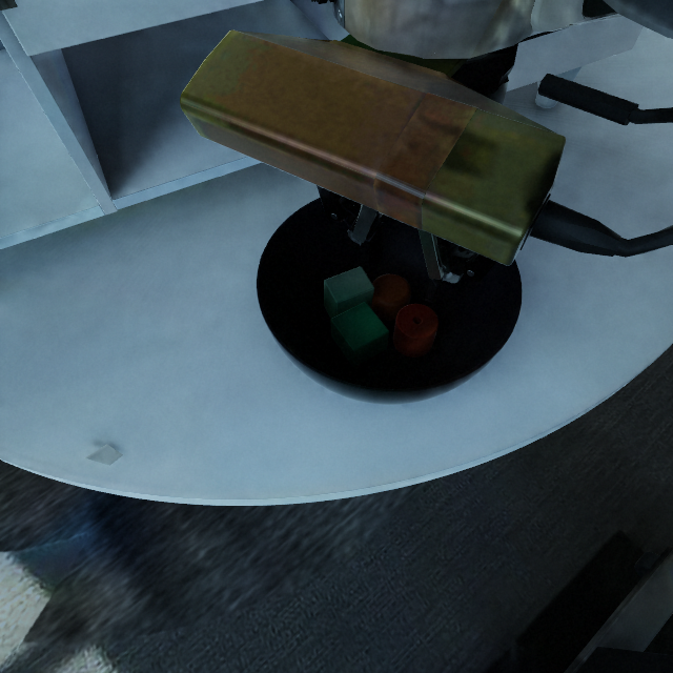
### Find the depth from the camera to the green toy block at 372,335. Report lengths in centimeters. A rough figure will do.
The camera is 31 centimetres from the green toy block at 372,335.

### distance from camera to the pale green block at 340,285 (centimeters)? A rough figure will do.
Approximately 32 centimetres.

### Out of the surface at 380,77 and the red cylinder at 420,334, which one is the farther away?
The red cylinder at 420,334, by depth.

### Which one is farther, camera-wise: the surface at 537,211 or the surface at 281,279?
Looks like the surface at 281,279.

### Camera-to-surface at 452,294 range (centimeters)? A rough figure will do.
Maybe 35 centimetres.

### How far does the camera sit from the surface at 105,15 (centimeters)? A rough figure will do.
The camera is 23 centimetres from the surface at 105,15.

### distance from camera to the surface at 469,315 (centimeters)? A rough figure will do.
Somewhere near 33 centimetres.

